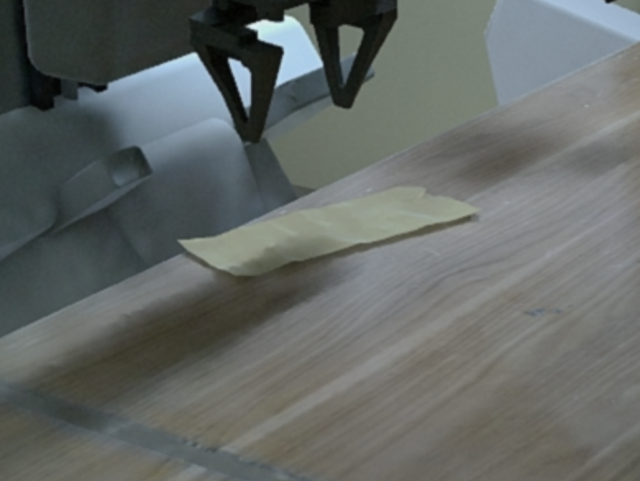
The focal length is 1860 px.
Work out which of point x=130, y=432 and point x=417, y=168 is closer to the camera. Point x=130, y=432, I think.
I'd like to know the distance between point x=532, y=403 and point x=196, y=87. Around 0.76 m, point to point.
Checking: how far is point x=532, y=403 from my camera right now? Maybe 1.06 m.
